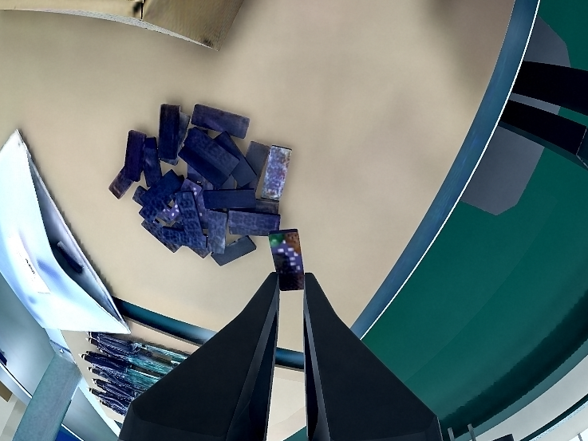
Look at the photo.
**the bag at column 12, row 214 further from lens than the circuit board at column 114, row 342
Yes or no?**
No.

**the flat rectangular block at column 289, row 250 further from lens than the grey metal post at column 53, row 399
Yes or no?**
No.

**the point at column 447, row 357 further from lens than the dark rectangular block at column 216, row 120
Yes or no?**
Yes.

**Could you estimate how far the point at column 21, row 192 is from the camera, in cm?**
13.1 cm.

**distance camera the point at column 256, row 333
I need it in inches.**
2.5 in.

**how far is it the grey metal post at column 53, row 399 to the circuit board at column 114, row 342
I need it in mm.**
197 mm.

